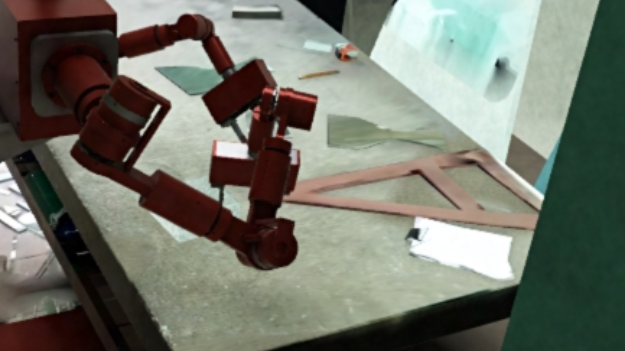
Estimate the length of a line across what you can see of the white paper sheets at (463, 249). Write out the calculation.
Actual size: about 23.2 cm
Edges: (405, 237), (506, 259)
Apparent size = sqrt((506 - 405)^2 + (259 - 237)^2) = 103 px
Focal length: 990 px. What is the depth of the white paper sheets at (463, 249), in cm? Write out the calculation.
Depth = focal length * actual size / apparent size = 990 * 23.2 / 103 = 223.0 cm
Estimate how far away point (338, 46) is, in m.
3.084
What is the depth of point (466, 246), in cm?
226.2
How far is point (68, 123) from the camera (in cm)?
175.1
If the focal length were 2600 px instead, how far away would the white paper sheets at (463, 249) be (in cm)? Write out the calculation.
Depth = focal length * actual size / apparent size = 2600 * 23.2 / 103 = 585.6 cm
